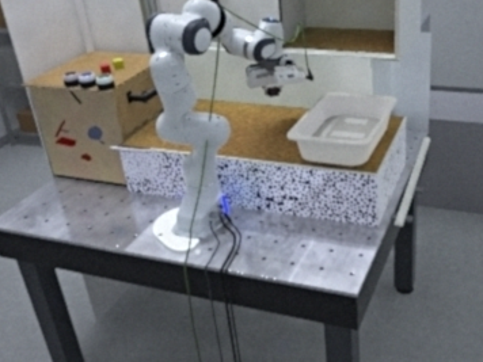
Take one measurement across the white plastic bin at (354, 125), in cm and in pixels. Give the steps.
Real span: about 31.1 cm
Edge pixels: (294, 125), (383, 131)
Span in the image = sqrt((383 - 294)^2 + (131 - 125)^2) = 89 px
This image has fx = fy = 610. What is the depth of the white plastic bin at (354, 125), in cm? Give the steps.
Distance = focal length * real span / span in the image = 610 * 31.1 / 89 = 213.2 cm
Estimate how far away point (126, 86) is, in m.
2.331
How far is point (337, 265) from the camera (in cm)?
187.2
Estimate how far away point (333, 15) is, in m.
2.634
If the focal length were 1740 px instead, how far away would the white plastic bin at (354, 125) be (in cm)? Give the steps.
Distance = focal length * real span / span in the image = 1740 * 31.1 / 89 = 608.0 cm
